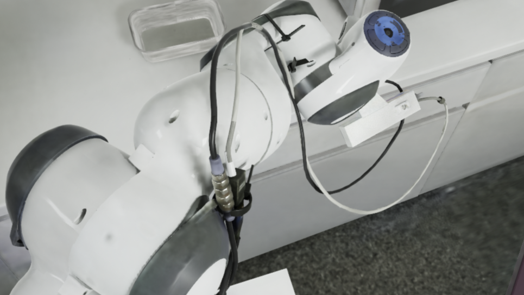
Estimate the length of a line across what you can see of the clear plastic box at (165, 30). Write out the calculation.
Actual size: about 17.7 cm
Endpoints: (132, 38), (224, 18)
Apparent size = sqrt((224 - 132)^2 + (38 - 18)^2) = 94 px
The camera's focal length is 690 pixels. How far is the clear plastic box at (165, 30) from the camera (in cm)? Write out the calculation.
Distance from the camera = focal length * actual size / apparent size = 690 * 17.7 / 94 = 129.9 cm
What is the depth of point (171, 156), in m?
0.608
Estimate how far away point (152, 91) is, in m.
1.302
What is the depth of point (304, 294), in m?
2.021
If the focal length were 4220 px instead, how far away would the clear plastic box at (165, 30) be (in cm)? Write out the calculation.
Distance from the camera = focal length * actual size / apparent size = 4220 * 17.7 / 94 = 794.6 cm
